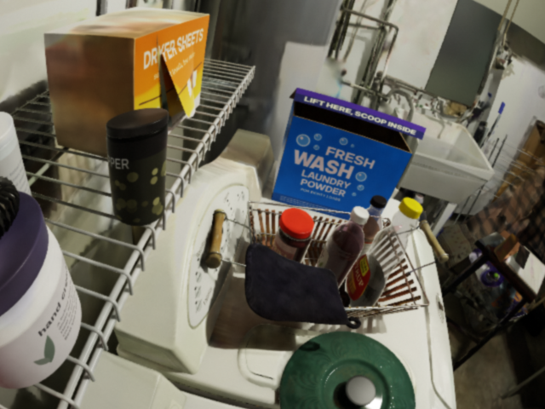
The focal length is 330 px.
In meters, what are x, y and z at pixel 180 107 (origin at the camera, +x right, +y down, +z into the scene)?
(-0.113, -0.119, 0.378)

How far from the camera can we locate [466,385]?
1.434 meters

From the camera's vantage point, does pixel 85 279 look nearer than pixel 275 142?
Yes

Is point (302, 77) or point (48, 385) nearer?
point (48, 385)

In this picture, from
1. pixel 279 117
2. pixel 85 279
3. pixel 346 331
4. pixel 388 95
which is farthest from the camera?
pixel 388 95

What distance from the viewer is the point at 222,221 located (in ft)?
1.778

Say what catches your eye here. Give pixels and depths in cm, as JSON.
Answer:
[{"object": "box", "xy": [143, 63], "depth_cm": 25.6}, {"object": "dark cloth", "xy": [317, 288], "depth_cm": 49.9}]

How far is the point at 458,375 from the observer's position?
148.5 cm

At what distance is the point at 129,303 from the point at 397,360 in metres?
0.458

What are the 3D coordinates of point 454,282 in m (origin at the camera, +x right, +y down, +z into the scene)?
(0.918, 0.385, 1.432)

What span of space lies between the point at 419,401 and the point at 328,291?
0.279 meters

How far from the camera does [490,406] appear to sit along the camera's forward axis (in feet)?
4.361

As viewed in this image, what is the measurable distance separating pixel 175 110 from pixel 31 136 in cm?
30.4

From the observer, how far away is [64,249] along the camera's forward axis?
2.076 feet

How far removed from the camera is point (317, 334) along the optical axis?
1.761ft

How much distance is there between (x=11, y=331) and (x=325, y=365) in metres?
0.462

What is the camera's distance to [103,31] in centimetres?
23.7

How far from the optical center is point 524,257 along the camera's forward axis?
3.752 feet
